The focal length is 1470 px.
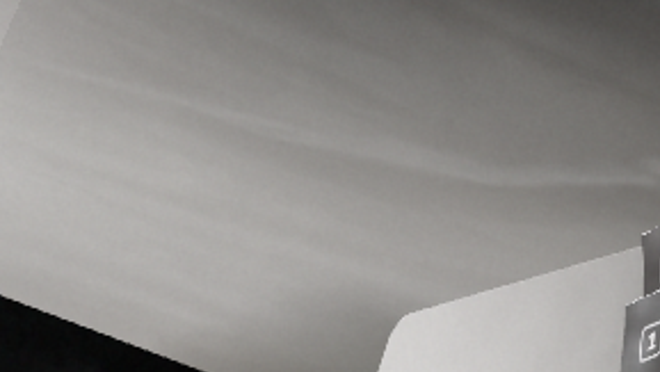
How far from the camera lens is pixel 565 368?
0.707 m

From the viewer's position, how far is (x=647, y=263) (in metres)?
0.630

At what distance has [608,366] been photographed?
666 millimetres

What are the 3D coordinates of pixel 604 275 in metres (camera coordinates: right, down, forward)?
(0.132, 0.043, 0.706)

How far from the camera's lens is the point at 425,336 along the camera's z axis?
90.5 cm

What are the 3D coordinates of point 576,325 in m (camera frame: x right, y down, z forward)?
(0.119, 0.067, 0.713)

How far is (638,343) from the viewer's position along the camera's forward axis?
1.919 feet

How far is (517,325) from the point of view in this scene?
30.74 inches

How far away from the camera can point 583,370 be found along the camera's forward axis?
0.688m

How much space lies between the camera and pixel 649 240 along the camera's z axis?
0.631 metres

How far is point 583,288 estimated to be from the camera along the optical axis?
72.2cm
